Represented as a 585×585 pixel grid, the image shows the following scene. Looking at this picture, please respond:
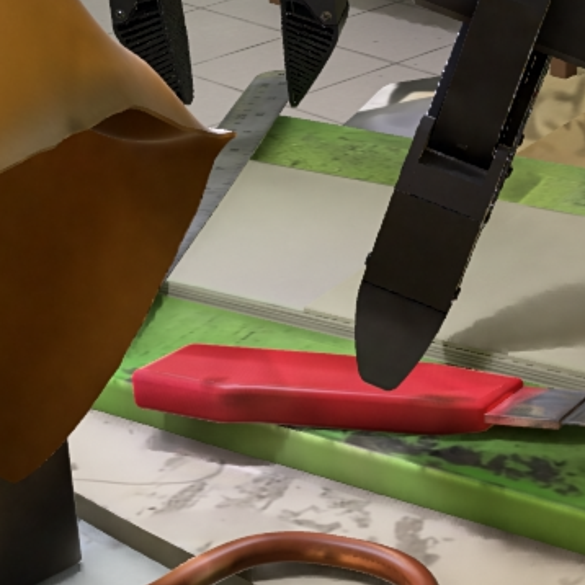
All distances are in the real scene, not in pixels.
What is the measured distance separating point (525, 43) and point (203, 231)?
0.28 meters

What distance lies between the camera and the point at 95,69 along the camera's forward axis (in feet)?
1.19

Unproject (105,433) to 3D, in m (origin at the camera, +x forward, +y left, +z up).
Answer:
(0.603, 0.066, -0.050)

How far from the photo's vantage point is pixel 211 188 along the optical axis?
2.467ft

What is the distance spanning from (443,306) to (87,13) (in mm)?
154

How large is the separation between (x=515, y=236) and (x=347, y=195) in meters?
0.09

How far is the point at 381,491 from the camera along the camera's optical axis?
551 millimetres

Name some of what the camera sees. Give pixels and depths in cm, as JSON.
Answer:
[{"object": "red utility knife", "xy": [443, 402], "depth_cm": 54.6}]

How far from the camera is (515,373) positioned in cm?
58.6

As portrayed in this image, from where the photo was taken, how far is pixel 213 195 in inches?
29.31

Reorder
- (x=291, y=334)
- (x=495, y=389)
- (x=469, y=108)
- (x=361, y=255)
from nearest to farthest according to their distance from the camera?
1. (x=469, y=108)
2. (x=495, y=389)
3. (x=291, y=334)
4. (x=361, y=255)

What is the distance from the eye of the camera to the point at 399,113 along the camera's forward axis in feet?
6.54

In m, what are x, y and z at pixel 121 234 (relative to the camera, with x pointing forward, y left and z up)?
(0.471, 0.047, 0.016)

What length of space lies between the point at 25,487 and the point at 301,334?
144mm

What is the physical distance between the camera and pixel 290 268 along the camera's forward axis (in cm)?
66.9

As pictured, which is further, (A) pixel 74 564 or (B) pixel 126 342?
(A) pixel 74 564

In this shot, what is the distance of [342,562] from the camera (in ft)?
1.67

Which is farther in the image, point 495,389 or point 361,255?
point 361,255
